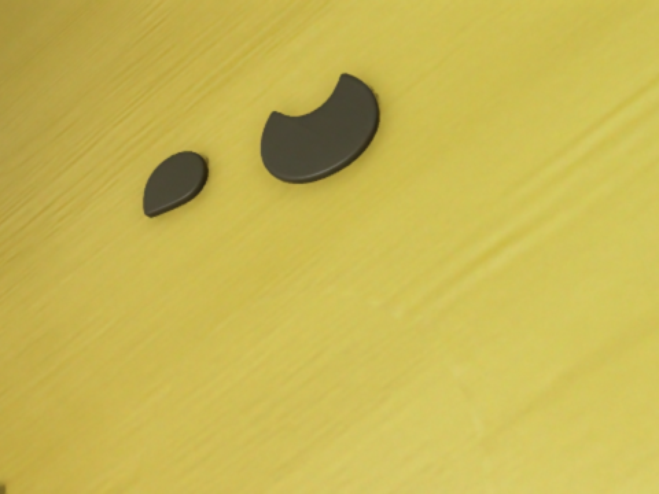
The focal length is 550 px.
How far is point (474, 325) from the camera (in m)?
0.145
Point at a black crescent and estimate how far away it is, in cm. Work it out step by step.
Pixel: (335, 129)
Endpoints: (263, 164), (377, 102)
Size in the image = √((377 - 263)² + (164 - 102)²) = 130 px
Real size ≈ 4.4 cm
Depth = focal length × real size / size in the image = 550 × 4.4 / 130 = 18.6 cm
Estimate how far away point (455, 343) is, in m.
0.145
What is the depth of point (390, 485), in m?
0.138
